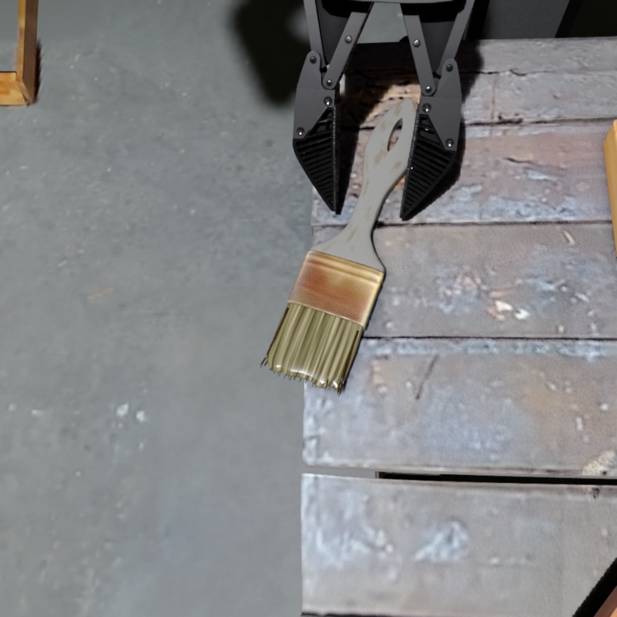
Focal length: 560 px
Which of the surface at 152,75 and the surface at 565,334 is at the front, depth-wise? the surface at 565,334
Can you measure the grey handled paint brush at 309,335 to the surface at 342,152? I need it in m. 0.147m
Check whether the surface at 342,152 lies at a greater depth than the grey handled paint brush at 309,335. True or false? true
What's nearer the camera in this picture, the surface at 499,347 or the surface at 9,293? the surface at 499,347
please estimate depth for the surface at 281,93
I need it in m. 1.470m
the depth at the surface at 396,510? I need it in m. 0.317m
